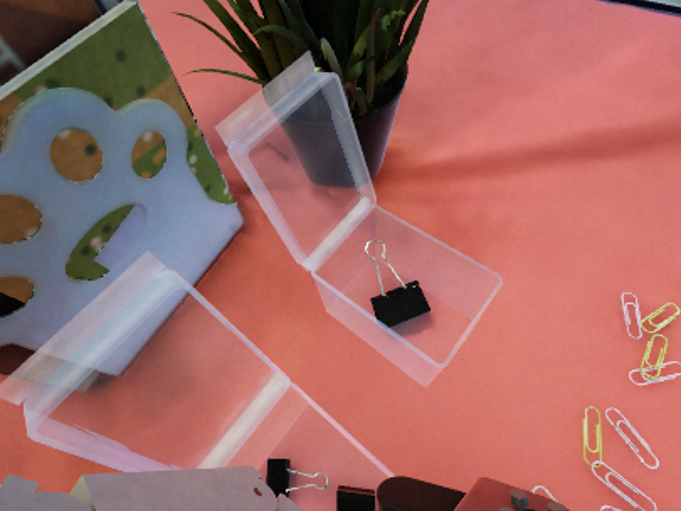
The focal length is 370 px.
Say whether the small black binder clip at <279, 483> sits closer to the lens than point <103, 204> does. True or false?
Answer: false
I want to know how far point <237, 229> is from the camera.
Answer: 26.5cm
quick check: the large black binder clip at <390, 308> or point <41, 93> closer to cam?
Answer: point <41, 93>
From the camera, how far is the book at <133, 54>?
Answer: 13.7cm
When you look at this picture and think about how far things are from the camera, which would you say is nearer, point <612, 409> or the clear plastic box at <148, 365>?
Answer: the clear plastic box at <148, 365>
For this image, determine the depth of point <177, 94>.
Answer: 16.5cm
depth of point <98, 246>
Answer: 16.4cm
